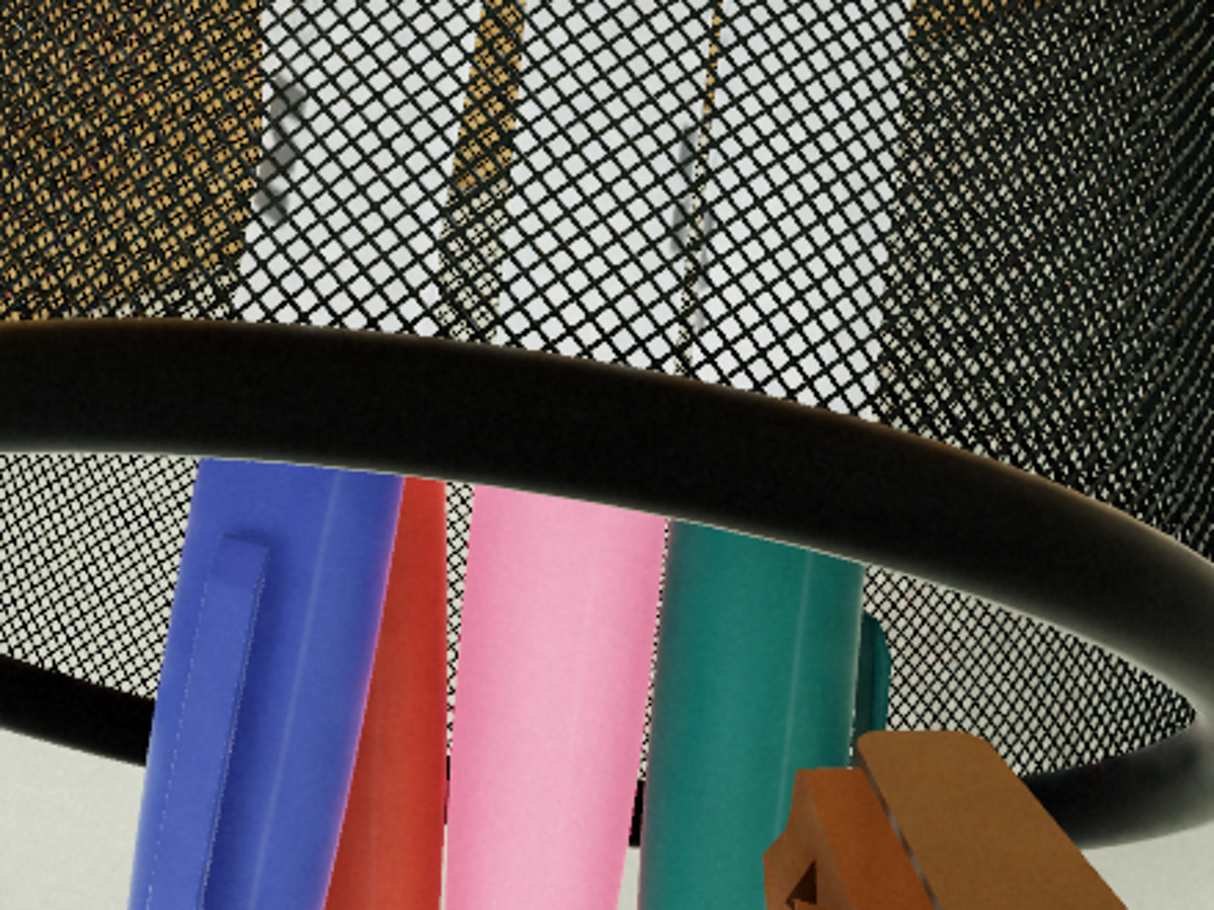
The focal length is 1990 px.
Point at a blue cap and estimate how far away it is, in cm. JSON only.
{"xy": [211, 861], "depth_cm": 12.7}
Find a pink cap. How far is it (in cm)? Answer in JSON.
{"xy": [531, 784], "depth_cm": 13.8}
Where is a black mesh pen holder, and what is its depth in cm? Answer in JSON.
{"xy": [1102, 585], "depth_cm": 7.7}
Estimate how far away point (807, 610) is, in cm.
13.0
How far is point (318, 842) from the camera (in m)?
0.129
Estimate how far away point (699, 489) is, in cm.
7.2
